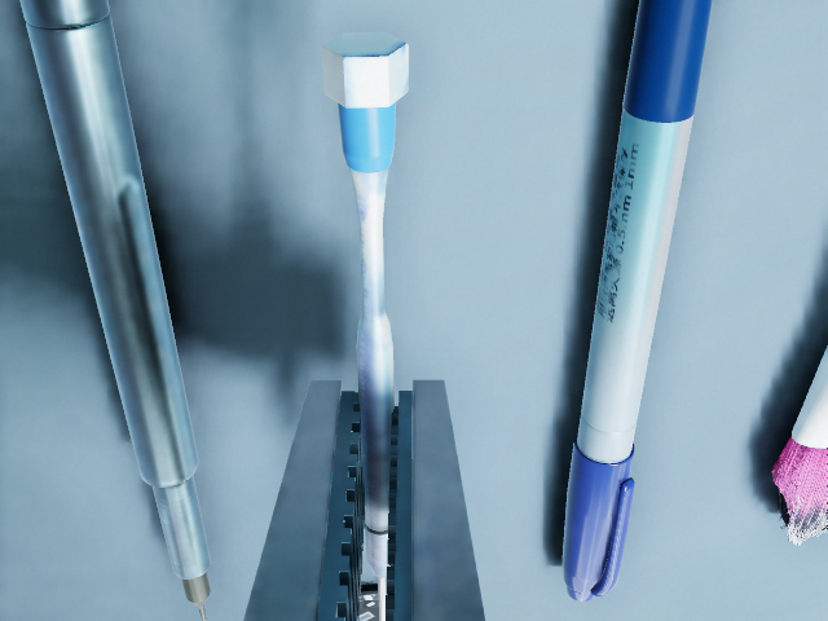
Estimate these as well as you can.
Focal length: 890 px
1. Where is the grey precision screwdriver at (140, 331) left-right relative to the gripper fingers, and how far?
0.039 m left
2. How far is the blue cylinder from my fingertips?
Roughly 0.052 m
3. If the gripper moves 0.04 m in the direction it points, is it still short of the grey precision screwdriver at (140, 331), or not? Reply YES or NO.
NO
